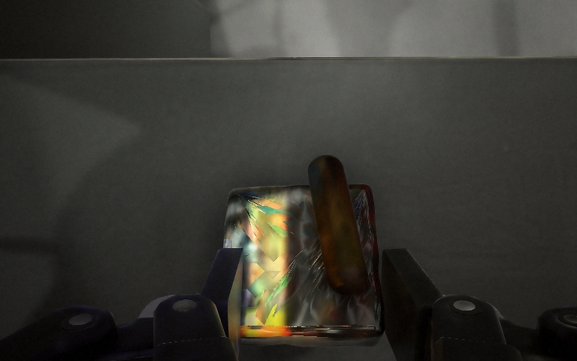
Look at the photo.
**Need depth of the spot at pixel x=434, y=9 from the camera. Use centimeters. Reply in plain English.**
The camera is separated from the spot at pixel x=434, y=9 by 98 centimeters.

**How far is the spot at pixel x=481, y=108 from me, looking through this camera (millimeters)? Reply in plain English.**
The estimated depth of the spot at pixel x=481, y=108 from the camera is 175 millimeters.

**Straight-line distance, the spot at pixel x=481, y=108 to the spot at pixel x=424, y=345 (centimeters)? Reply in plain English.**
The actual distance between the spot at pixel x=481, y=108 and the spot at pixel x=424, y=345 is close to 9 centimeters.

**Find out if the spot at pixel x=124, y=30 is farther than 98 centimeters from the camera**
no

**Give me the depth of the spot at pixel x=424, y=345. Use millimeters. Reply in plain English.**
The spot at pixel x=424, y=345 appears at a camera distance of 111 millimeters.

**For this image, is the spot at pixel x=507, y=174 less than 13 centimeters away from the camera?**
no

